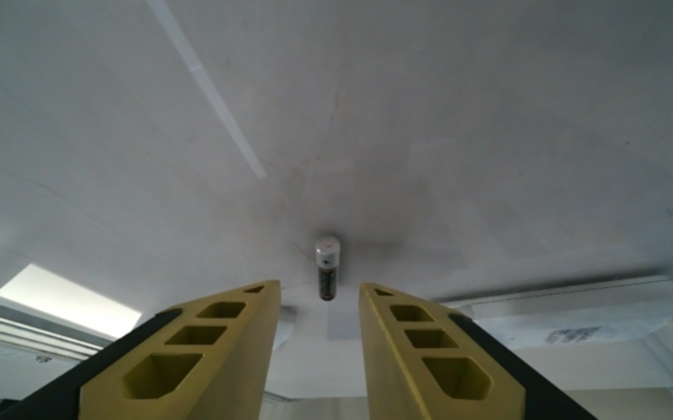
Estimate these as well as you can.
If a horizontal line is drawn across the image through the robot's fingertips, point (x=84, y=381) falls below it.
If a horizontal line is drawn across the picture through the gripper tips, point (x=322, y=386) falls below it.
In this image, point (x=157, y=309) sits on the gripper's left.
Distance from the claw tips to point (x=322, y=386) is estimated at 0.362m.
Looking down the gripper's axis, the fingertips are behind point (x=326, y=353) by 0.070m.
